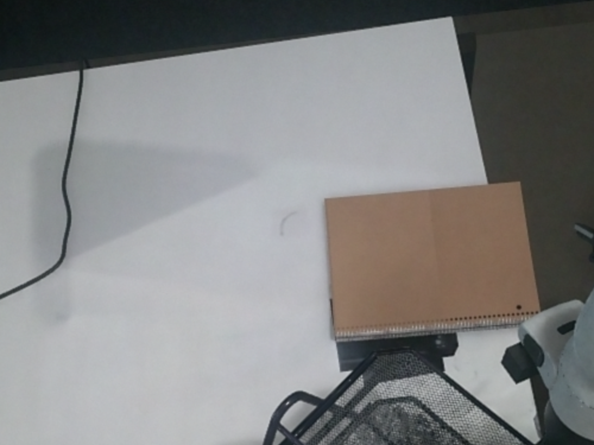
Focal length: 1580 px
Give me the range from the camera to the spiral notebook located at (x=384, y=255).
=> about 6.6 ft
If I'm looking through this camera, how far away is the surface at (x=219, y=349)?
=> about 6.5 ft
Let me know whether the surface at (x=291, y=58) is farther from the camera than 4 ft. Reply YES or NO.
=> YES
Compute the depth of the surface at (x=63, y=94) in camera coordinates.
=> about 7.2 ft
For this image, determine the depth of the surface at (x=152, y=110).
=> about 7.1 ft
